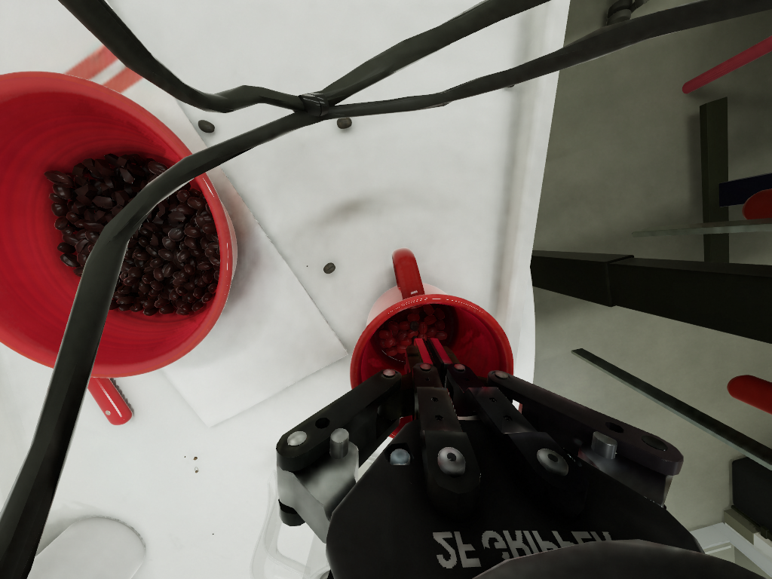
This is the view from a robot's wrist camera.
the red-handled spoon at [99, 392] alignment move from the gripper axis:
Left by 26.5 cm, down by 5.1 cm.
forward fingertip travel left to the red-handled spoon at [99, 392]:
3.7 cm.
